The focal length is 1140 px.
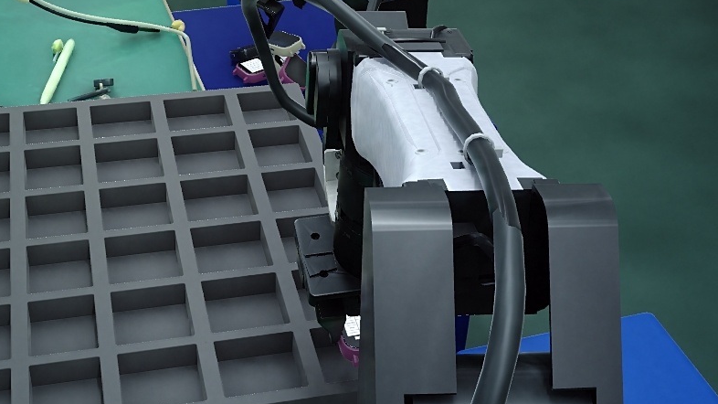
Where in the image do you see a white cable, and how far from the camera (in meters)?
(39, 1), 1.273 meters

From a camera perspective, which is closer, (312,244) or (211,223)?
(312,244)

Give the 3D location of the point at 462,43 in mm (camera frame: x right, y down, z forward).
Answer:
(55, -85, 606)

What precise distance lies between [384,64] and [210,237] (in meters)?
0.428

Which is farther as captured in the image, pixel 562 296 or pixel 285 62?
pixel 285 62

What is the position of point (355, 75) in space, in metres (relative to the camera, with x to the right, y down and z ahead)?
(-0.002, -0.065, 0.582)

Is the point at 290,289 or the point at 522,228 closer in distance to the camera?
the point at 522,228

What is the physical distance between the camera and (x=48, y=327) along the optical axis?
34.57 inches

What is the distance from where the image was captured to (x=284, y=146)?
3.593 ft

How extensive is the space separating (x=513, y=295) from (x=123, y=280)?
62.4 centimetres

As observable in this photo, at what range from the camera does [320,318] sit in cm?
74.9

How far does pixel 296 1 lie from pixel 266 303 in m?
0.652

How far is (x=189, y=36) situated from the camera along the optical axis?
5.161ft

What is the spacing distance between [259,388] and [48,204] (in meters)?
0.279

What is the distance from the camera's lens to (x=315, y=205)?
102.3cm

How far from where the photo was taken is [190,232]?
947mm

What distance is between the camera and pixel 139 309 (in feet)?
2.954

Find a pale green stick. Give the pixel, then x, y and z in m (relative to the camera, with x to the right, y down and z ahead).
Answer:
(68,48), at (-0.338, -0.178, 1.311)

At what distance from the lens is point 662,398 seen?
1.340m
